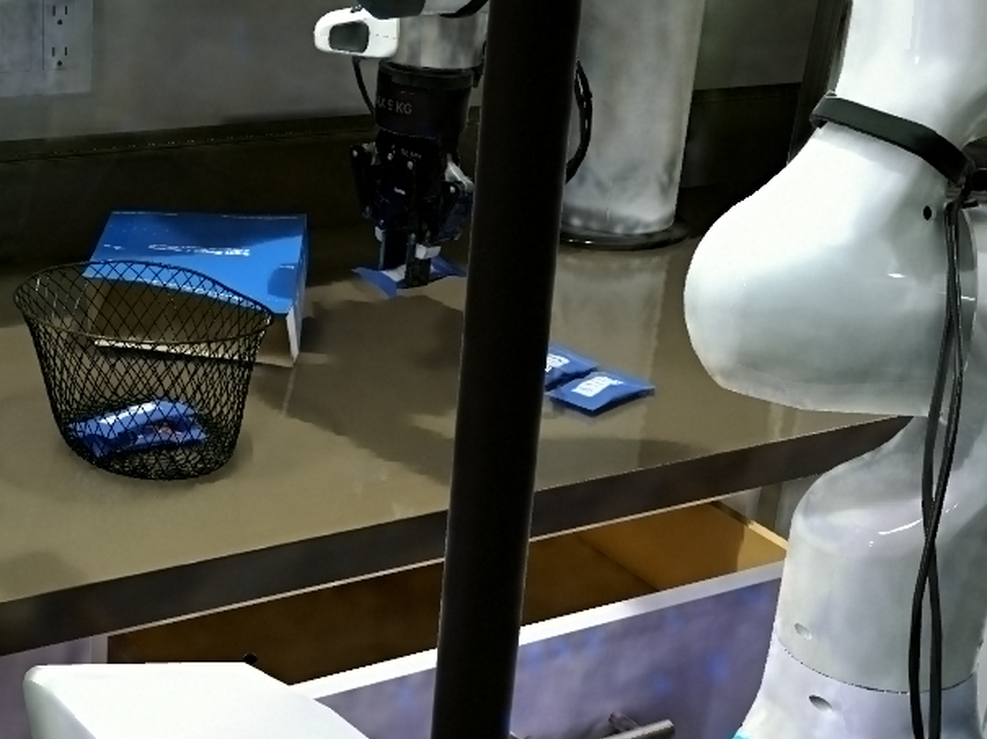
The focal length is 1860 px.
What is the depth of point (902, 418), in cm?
154.7
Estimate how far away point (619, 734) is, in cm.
127.0
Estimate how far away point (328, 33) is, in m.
1.418
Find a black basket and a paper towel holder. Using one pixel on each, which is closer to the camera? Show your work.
Black basket: at (149, 475), depth ≈ 132.5 cm
Paper towel holder: at (589, 238), depth ≈ 190.3 cm
Comparison: 132.5 < 190.3
Closer to the camera: black basket
